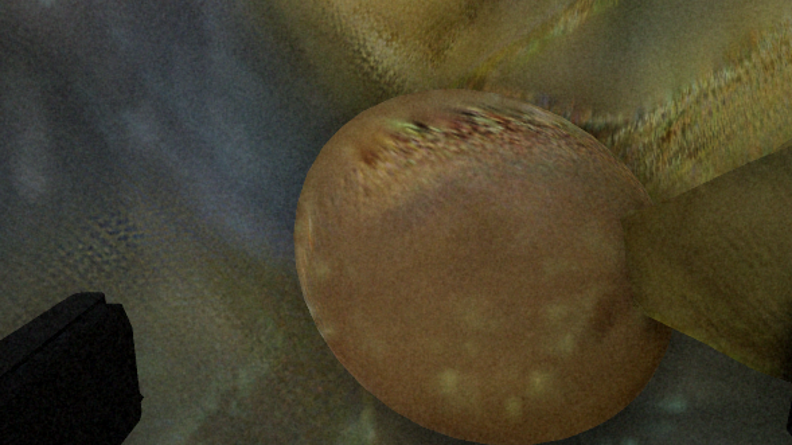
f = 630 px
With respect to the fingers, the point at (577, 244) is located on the right.
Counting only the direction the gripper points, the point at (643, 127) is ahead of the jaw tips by 1.6 inches.
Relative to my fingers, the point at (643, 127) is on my right.
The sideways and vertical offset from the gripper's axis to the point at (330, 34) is 0.9 inches left and 1.3 inches up.
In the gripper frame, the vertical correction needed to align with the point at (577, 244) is 0.4 inches up.
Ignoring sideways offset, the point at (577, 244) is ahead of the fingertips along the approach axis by 0.4 inches.
